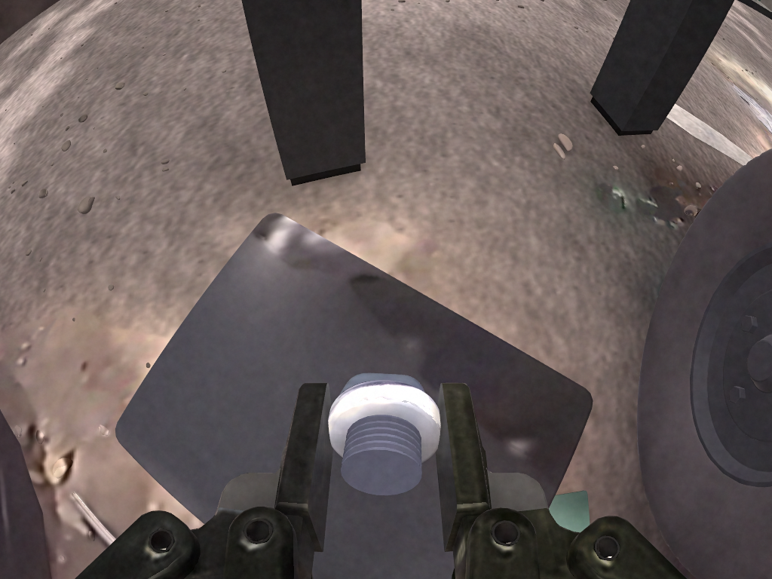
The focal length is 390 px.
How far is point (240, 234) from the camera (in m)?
0.500
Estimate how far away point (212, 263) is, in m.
0.480
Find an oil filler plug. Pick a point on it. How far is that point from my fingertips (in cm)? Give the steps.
Where the fingertips would meet: at (383, 408), depth ≈ 10.0 cm
Oil filler plug: at (362, 430), depth ≈ 8.9 cm
Forward = object depth - fingertip depth = 8.9 - 10.0 = -1.1 cm
Right of the fingertips ≈ -0.5 cm
Down from the fingertips ≈ 0.2 cm
Total distance = √(forward² + right² + down²) = √((-1.1)² + (-0.5)² + 0.2²) = 1.2 cm
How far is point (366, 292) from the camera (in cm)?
23.7
